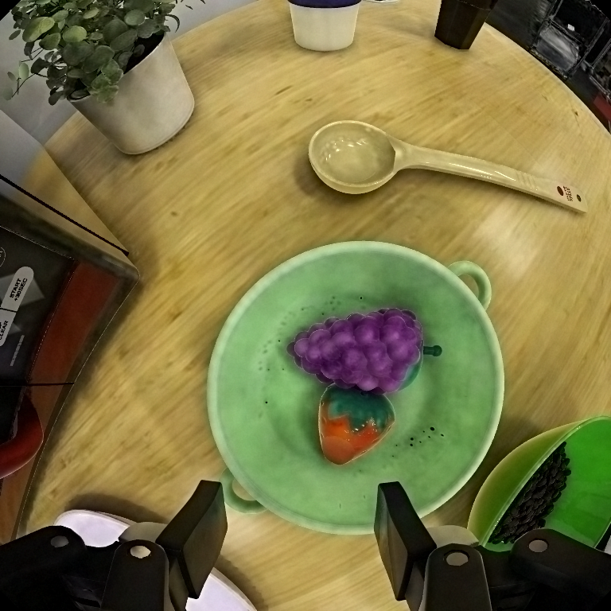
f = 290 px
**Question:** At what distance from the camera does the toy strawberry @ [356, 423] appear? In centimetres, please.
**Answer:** 13.5 centimetres.

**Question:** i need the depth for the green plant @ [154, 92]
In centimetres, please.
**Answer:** 16.3 centimetres.

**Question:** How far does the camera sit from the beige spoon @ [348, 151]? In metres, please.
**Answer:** 0.201 metres.

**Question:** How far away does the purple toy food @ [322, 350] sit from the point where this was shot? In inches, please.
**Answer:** 5.9 inches.

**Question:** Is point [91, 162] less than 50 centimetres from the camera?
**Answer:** Yep.

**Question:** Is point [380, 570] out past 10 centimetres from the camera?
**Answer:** Yep.

